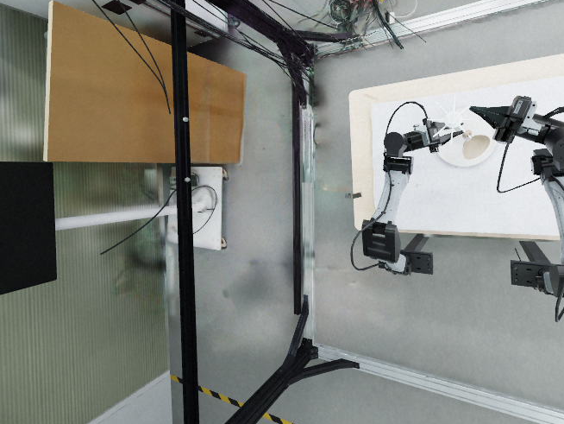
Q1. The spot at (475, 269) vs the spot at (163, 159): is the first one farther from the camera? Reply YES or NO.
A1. NO

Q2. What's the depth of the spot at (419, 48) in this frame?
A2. 4.9 ft

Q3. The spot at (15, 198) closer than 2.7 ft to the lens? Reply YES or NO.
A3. NO

